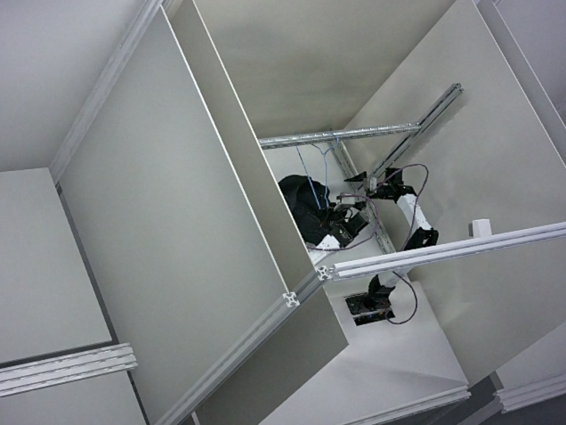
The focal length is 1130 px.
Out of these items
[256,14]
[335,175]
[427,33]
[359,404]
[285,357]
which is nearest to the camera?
[285,357]

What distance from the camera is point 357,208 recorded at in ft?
14.33

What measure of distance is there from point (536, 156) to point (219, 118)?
1260 mm

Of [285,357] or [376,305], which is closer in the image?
[285,357]

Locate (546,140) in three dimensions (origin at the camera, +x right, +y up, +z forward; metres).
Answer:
(0.940, 0.257, 4.024)

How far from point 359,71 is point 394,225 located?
2.209 ft

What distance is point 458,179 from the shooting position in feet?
14.43

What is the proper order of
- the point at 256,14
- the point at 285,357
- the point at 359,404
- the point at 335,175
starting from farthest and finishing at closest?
the point at 335,175, the point at 359,404, the point at 256,14, the point at 285,357

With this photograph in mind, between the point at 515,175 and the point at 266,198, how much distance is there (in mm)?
1236

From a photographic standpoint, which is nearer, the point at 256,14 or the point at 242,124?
the point at 242,124

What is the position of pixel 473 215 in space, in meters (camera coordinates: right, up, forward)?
(0.736, -0.010, 4.352)

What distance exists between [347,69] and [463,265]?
89.4cm

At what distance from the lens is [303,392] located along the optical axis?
4.07 metres

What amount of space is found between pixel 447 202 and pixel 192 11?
1.44 metres

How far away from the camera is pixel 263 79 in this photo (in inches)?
167.31

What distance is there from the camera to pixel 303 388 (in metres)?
4.08

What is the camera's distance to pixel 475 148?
4.31 metres

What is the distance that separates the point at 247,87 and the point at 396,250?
3.273 ft

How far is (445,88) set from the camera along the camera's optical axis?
4407mm

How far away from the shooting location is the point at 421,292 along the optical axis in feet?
15.12

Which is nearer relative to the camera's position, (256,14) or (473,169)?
(256,14)

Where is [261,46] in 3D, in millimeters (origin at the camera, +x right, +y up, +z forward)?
(-78, 590, 4024)

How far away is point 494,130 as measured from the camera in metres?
4.22
